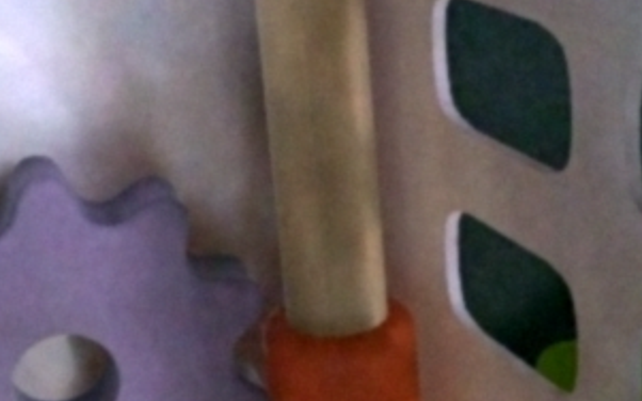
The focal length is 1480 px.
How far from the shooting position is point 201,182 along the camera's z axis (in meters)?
0.184

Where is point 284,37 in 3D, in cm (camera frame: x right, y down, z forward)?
(-0.4, -1.8, 16.6)

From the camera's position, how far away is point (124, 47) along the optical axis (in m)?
0.176

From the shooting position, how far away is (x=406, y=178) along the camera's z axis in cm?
18.2

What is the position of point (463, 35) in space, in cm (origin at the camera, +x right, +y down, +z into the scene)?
(1.8, -2.1, 19.4)

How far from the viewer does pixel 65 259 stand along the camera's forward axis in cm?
17.1

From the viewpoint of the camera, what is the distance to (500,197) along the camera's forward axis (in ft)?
0.527

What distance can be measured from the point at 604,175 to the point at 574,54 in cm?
1.2

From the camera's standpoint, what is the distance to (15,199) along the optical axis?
0.168m

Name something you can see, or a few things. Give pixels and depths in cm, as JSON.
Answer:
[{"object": "purple toy", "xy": [154, 295], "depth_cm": 17.5}]

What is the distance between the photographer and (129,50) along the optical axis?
0.577 feet

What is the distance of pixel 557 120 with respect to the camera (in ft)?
0.661

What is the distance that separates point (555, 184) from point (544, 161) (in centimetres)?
5.4

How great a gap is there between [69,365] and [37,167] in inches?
1.13

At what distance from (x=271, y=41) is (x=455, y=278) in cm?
3.6
